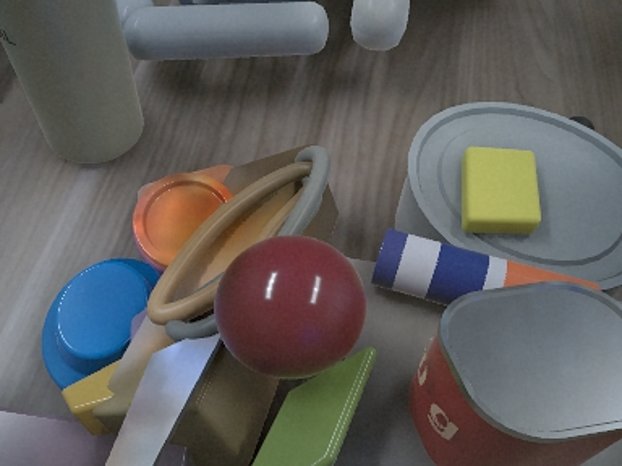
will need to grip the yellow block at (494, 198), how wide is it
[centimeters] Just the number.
3.5
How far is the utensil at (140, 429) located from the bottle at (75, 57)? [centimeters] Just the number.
18.7
